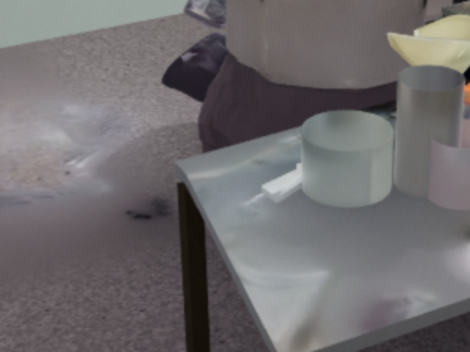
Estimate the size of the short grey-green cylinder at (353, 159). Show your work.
True size: about 21.6 cm
Opposite edges: (300, 159), (392, 159)
Size in pixels = 392 - 300 = 92 px
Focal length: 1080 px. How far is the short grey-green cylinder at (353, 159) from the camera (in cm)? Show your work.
Depth = focal length * true size / size in pixels = 1080 * 21.6 / 92 = 253.6 cm
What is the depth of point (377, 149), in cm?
251.6
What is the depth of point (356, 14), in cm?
302.9
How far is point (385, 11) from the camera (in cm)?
306.8
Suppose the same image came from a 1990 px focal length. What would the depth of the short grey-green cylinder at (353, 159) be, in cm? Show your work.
Depth = focal length * true size / size in pixels = 1990 * 21.6 / 92 = 467.2 cm
